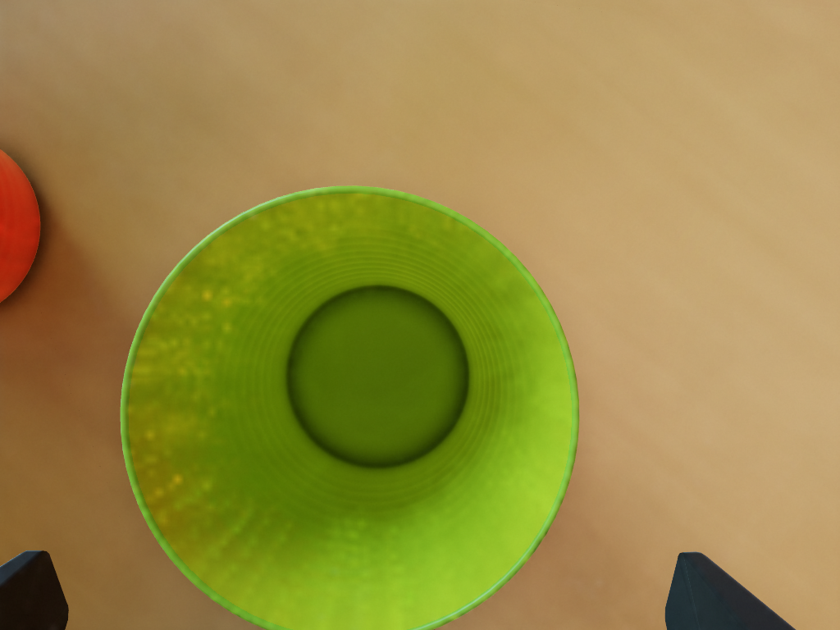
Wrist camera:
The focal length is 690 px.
how far the green plastic cup located at (434, 362) from gripper fingers
(in cm)
My estimate: 9.7 cm.
What distance along the pointing axis separates the jaws from the spot at pixel (741, 520)? (in cm)
Looks like 7.4 cm.
Where does the spot at pixel (700, 263) sit, left or right, with respect to the gripper?
Right, no doubt.
Please say whether the spot at pixel (518, 561) lies to the right of the robot's hand. (yes/no)
yes
Moving forward 27 cm along where it's aimed, does the hand stay short of the spot at pixel (700, 263)? (yes/no)
no
